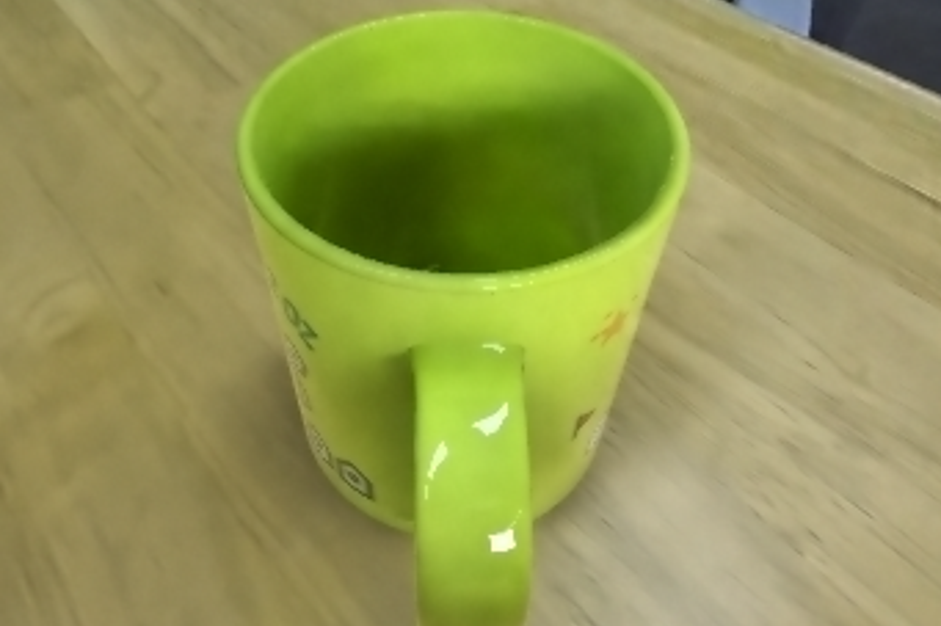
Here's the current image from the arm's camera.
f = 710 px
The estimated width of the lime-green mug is 8 cm.
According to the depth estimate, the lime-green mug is 21 cm from the camera.
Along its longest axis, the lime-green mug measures 12 cm.
